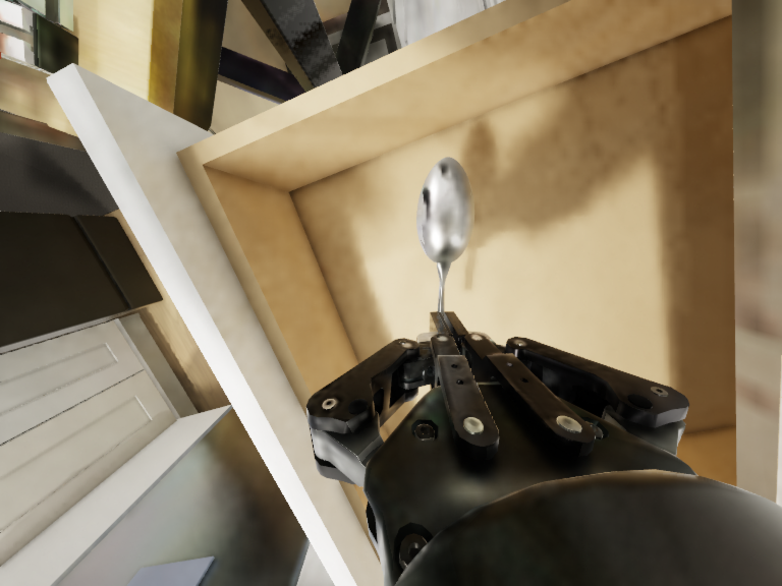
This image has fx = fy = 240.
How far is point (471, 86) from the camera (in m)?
0.175
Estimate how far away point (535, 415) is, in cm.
7.1
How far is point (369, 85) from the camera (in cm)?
13.8
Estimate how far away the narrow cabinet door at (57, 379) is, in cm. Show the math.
Actual span ≈ 23.1 cm
Edges: (38, 342), (72, 406)
Apparent span = √((72 − 38)² + (406 − 342)²) = 72 px
Depth = focal length × actual span / apparent span = 240 × 23.1 / 72 = 77.0 cm
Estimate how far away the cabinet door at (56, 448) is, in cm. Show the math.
Actual span ≈ 26.9 cm
Edges: (37, 425), (91, 491)
Apparent span = √((91 − 37)² + (491 − 425)²) = 85 px
Depth = focal length × actual span / apparent span = 240 × 26.9 / 85 = 76.0 cm
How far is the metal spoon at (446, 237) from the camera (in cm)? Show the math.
Actual span ≈ 3.2 cm
Edges: (418, 237), (471, 237)
Apparent span = 471 − 418 = 53 px
Depth = focal length × actual span / apparent span = 240 × 3.2 / 53 = 14.5 cm
